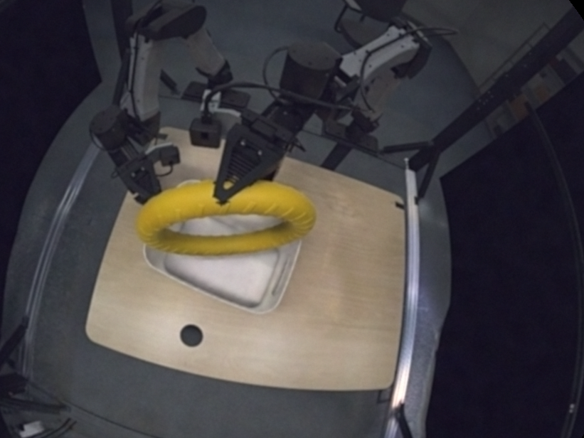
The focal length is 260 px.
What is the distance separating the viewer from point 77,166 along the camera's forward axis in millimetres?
1061

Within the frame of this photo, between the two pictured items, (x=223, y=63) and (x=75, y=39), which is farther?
(x=75, y=39)

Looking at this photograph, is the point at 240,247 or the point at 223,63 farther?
the point at 223,63

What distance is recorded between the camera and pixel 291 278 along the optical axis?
598mm

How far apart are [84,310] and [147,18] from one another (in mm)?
1190

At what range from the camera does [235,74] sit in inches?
64.07

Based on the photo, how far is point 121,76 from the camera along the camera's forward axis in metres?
1.06

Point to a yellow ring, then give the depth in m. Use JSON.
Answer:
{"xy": [194, 207], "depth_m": 0.258}

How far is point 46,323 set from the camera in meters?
0.74

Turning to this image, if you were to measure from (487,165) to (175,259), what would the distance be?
1.92 metres

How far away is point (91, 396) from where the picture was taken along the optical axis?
2.321 feet

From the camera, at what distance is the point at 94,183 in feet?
3.50

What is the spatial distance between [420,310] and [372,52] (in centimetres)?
149.6

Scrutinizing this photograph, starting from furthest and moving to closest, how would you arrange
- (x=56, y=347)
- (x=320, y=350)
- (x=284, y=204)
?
(x=56, y=347), (x=320, y=350), (x=284, y=204)

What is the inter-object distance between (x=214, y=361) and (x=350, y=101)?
1.854 feet

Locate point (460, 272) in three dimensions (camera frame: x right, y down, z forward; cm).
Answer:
(117.4, 35.8, 148.0)

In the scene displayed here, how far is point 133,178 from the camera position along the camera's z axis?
15.42 inches

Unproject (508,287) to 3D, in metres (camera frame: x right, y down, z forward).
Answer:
(1.259, 0.377, 1.069)
